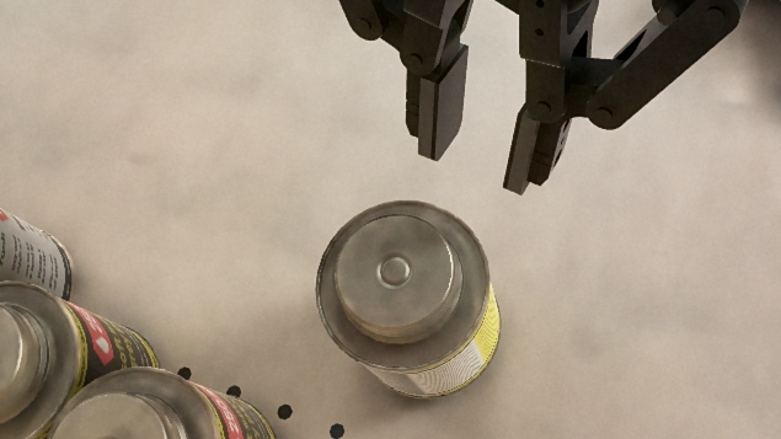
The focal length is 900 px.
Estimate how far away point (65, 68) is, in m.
0.469
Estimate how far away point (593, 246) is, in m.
0.414
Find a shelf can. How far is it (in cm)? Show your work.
Pixel: (438, 299)
Endpoints: (361, 363), (469, 228)
Size in the image = √((469 − 361)² + (363 − 228)²) = 173 px
Real size ≈ 6.4 cm
Depth = focal length × real size ÷ size in the image = 900 × 6.4 ÷ 173 = 33.3 cm
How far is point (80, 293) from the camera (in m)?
0.427
